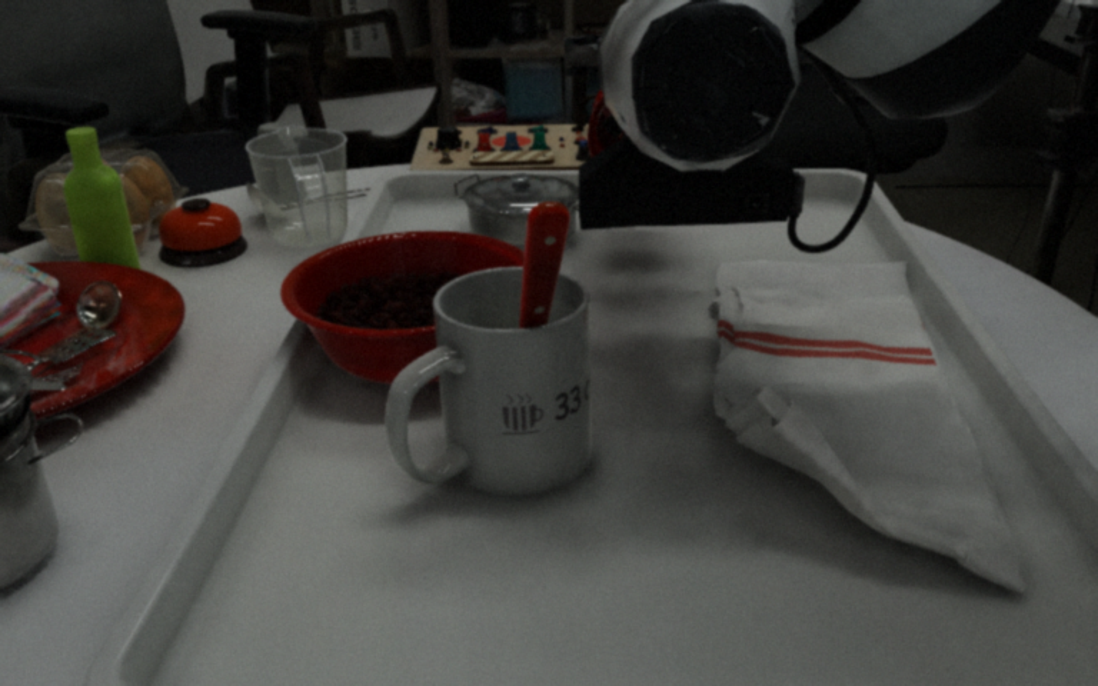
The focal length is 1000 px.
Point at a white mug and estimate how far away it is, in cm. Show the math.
Pixel: (483, 370)
Edge pixels: (488, 268), (488, 491)
Apparent size = 491 - 268 = 223 px
True size ~ 12.1 cm
Depth = focal length * true size / apparent size = 1000 * 12.1 / 223 = 54.3 cm
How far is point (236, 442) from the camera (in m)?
0.534
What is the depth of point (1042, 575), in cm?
46.5
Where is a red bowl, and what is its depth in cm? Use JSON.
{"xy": [476, 252], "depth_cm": 70.2}
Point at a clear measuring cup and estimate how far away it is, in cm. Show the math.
Pixel: (305, 195)
Edge pixels: (257, 186), (347, 186)
Apparent size = 347 - 257 = 90 px
True size ~ 7.3 cm
Depth = focal length * true size / apparent size = 1000 * 7.3 / 90 = 81.1 cm
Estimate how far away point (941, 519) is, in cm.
47.3
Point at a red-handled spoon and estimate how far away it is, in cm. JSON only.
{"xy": [555, 227], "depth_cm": 42.9}
